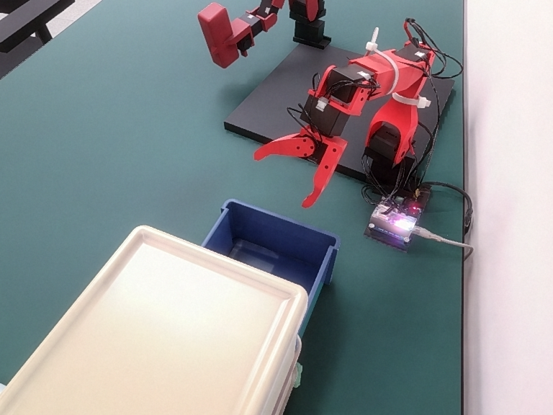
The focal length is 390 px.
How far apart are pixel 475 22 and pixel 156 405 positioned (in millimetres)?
834

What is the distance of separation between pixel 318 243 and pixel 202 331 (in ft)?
0.634

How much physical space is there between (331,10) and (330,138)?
1.994ft

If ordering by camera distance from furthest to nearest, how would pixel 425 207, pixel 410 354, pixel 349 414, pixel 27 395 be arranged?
pixel 425 207, pixel 410 354, pixel 349 414, pixel 27 395

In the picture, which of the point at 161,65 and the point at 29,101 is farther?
the point at 161,65

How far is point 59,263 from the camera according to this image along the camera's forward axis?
0.438 meters

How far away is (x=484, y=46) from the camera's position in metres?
0.628

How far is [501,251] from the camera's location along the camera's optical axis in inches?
14.84

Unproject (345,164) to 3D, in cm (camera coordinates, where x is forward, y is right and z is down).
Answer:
(51.6, 9.1, -5.7)

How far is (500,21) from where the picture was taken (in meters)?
0.574

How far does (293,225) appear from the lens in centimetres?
38.8

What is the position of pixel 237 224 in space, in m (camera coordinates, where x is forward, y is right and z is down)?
(0.430, -0.043, 0.019)

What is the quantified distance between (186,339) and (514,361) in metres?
0.257

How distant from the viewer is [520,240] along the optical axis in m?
0.342

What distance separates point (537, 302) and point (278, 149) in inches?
9.20

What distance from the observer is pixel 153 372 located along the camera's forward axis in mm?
208

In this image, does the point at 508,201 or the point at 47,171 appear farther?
the point at 47,171

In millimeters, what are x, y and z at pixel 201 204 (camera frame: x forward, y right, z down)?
(492, -95, -4)

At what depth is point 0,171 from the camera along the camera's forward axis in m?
0.526

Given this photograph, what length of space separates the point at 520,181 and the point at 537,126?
5.3cm

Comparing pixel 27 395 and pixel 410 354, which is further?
pixel 410 354

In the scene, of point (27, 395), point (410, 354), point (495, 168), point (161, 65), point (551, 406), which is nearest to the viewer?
point (27, 395)

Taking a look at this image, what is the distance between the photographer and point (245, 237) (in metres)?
0.444
